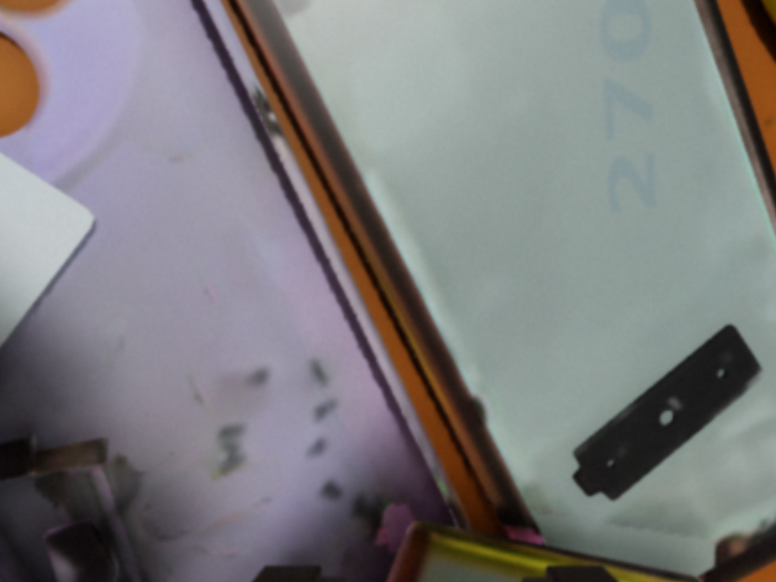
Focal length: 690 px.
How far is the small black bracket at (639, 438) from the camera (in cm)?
14.5
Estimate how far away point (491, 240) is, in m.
0.134
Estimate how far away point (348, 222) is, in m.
0.130
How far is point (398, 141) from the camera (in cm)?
12.8
